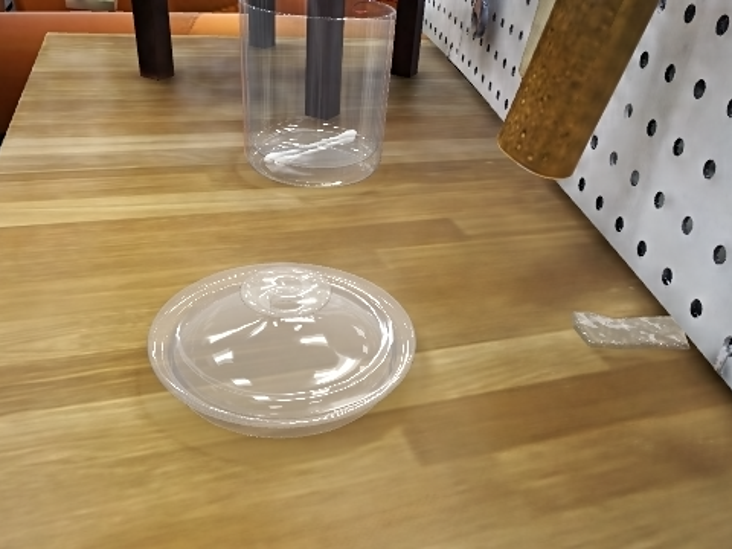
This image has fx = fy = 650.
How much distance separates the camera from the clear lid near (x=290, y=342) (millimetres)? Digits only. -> 218
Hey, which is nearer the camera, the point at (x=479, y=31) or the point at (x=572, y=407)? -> point at (x=572, y=407)
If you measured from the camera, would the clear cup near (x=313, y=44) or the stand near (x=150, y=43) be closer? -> clear cup
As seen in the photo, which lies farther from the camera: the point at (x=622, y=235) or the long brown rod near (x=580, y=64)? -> point at (x=622, y=235)
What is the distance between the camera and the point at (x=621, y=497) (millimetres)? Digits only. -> 195
